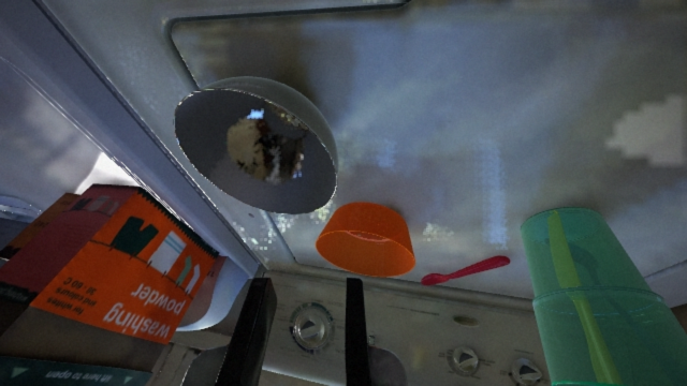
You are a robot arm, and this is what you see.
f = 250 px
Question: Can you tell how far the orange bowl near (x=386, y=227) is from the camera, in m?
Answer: It's 0.259m away.

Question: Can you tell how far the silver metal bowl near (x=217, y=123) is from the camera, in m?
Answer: It's 0.206m away.

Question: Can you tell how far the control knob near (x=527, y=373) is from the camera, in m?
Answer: It's 0.409m away.

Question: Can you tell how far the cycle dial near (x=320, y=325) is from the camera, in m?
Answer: It's 0.468m away.

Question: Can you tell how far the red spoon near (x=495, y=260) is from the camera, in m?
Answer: It's 0.323m away.

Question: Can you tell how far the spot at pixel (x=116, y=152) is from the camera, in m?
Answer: It's 0.316m away.

